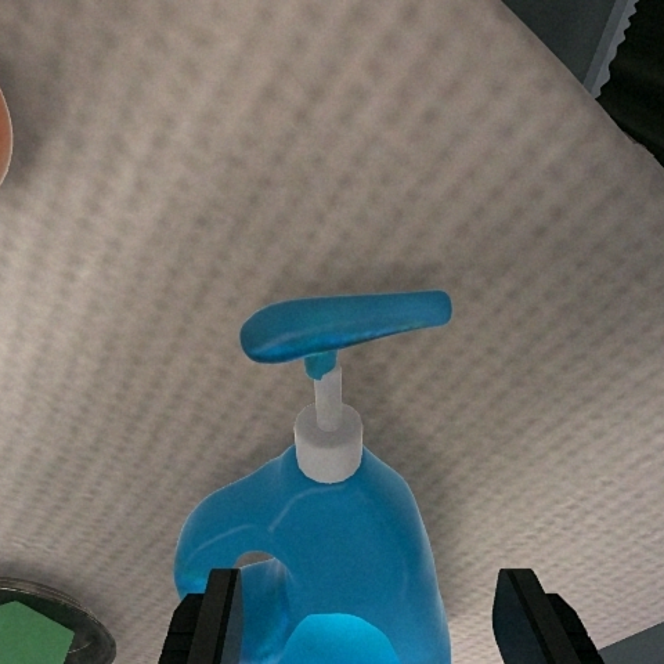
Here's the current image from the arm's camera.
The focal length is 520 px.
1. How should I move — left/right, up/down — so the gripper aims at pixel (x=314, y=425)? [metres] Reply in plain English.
The offset is 0.014 meters left and 0.005 meters up.
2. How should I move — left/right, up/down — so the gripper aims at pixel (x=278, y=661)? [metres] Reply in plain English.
The offset is 0.032 meters left and 0.136 meters down.
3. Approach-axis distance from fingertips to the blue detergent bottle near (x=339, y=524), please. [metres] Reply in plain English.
0.071 meters forward.
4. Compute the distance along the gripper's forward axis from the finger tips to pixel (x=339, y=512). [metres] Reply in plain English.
0.071 meters.
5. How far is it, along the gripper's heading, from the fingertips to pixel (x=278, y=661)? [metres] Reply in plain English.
About 0.084 meters, forward only.
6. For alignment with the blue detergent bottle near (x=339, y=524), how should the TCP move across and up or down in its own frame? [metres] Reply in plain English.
The in-plane displacement from the gripper axis to the blue detergent bottle near (x=339, y=524) amounts to 0.004 meters left and 0.040 meters down.
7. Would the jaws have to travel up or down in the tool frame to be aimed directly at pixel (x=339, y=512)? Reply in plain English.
To aim directly at pixel (x=339, y=512), the end effector must shift, in its own frame, down.
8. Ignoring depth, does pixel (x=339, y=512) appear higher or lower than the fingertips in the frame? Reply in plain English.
In the frame, pixel (x=339, y=512) appears higher than the fingertips.
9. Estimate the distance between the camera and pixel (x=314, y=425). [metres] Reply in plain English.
The depth is 0.196 meters.
